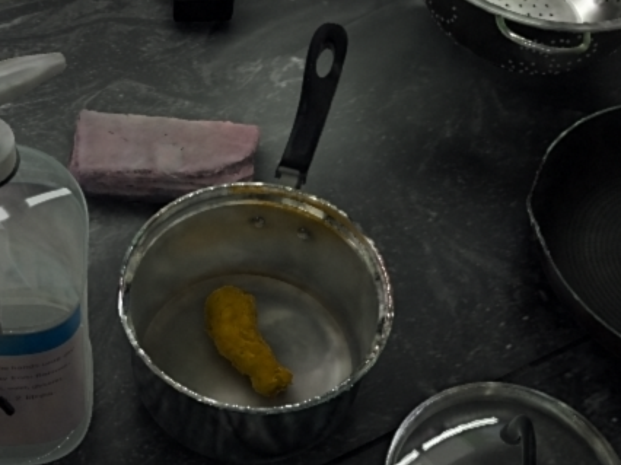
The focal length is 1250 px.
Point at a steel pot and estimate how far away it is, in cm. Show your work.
Location: (312, 264)
Endpoints: (119, 274), (364, 230)
Size in pixels = sqrt((364 - 119)^2 + (274 - 230)^2) = 249 px
Actual size: about 16.5 cm
Depth = focal length * actual size / size in pixels = 1250 * 16.5 / 249 = 82.8 cm
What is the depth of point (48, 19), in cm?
107.7
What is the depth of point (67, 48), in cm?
105.7
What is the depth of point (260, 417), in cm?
76.3
